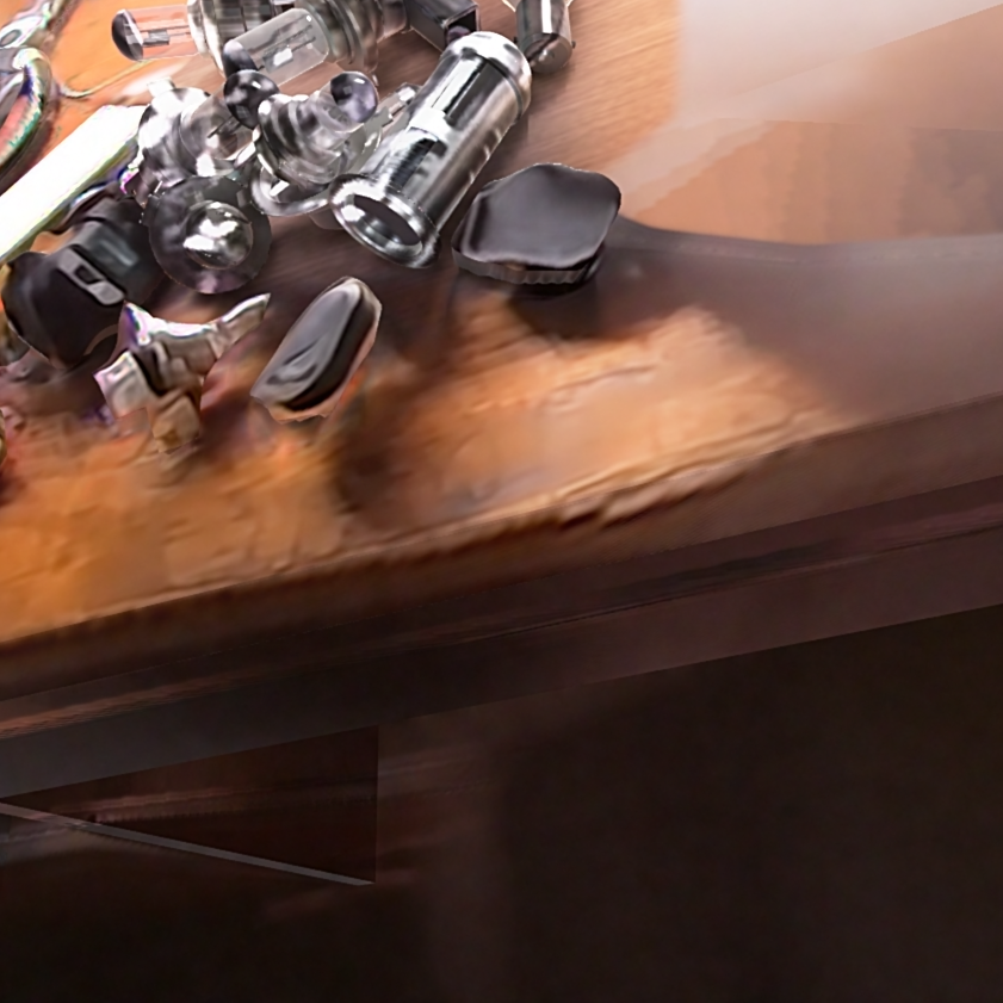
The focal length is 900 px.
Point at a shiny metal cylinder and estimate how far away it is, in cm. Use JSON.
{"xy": [495, 85], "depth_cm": 23.1}
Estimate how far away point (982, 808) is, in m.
0.781
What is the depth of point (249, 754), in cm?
79.5
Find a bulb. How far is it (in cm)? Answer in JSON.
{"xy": [327, 24], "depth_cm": 26.1}
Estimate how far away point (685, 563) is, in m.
0.241
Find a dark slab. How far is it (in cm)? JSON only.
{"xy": [512, 221], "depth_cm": 20.5}
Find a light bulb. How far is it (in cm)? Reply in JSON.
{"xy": [299, 147], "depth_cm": 21.6}
